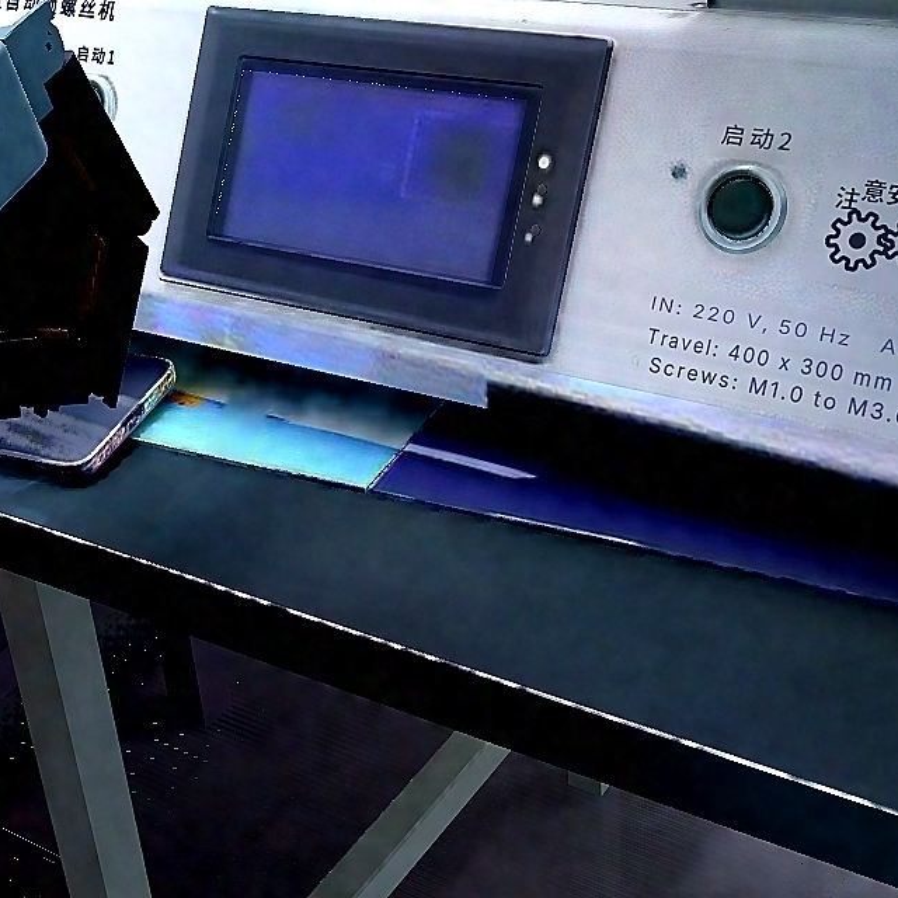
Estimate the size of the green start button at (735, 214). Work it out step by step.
Real size ≈ 1.7 cm
Opposite edges: (719, 231), (764, 186)
Size in the image = √((764 − 719)² + (231 − 186)²) = 64 px
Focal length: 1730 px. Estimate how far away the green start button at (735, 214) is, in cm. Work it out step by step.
Distance from the camera = focal length × real size / size in the image = 1730 × 1.7 / 64 = 46.0 cm
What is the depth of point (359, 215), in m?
0.547
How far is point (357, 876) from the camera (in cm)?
113.5
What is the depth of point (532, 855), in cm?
138.1
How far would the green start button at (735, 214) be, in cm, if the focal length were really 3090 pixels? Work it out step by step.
Distance from the camera = focal length × real size / size in the image = 3090 × 1.7 / 64 = 82.1 cm
